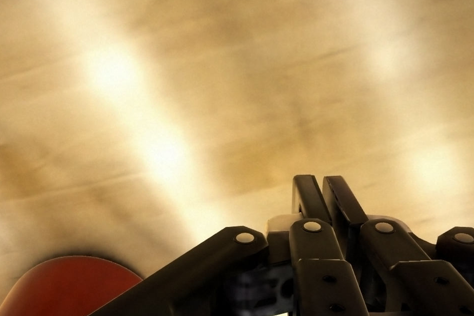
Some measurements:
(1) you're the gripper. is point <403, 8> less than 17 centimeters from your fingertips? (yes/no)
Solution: yes
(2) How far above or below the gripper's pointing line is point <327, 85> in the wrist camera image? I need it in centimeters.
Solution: In the end effector frame, the vertical misalignment between the approach axis and point <327, 85> is 3.5 centimeters up.
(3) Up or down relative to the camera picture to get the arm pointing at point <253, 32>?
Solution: In the camera picture, the jaws need to travel toward point <253, 32> by going up.
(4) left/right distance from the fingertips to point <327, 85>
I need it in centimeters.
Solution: The lateral offset of point <327, 85> from the gripper fingertips is 0.8 centimeters to the right.
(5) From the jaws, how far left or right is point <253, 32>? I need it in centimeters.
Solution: The lateral move that lines the hand up with point <253, 32> is 2.2 centimeters to the left.
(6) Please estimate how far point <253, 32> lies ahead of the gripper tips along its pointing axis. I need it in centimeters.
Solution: Depth-wise, along the approach, point <253, 32> lies in front of the fingers by 3.1 centimeters.
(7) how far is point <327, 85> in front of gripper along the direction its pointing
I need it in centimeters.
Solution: The forward distance from the fingertips along the tool axis to point <327, 85> is 3.3 centimeters.
